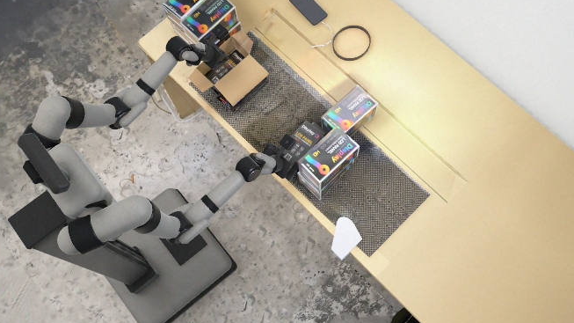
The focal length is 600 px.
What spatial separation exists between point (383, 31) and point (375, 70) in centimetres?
17.1

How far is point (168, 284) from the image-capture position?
103.37 inches

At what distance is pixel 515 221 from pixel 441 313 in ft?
1.346

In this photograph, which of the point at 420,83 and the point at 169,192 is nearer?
the point at 420,83

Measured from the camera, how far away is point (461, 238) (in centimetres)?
203.8

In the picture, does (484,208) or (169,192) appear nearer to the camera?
(484,208)

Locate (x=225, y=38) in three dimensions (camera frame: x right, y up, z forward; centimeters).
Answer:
(-22.7, 45.5, 222.0)

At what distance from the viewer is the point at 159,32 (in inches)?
91.98

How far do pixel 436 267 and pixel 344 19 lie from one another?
0.994m

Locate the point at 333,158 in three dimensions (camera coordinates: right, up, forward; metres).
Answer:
(0.150, 0.009, 1.930)

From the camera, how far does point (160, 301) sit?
2.606m

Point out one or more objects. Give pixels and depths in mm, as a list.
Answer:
- open cardboard box (242, 84): 2160 mm
- checkered mat (368, 201): 2090 mm
- dark grey smartphone (303, 3): 2334 mm

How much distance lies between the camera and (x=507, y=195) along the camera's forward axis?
207.5 centimetres

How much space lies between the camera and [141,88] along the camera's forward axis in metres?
1.900

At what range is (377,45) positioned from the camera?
7.465 feet

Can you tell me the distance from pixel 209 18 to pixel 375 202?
86.7cm

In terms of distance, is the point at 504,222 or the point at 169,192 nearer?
the point at 504,222

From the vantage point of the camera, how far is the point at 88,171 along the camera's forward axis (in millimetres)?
1613
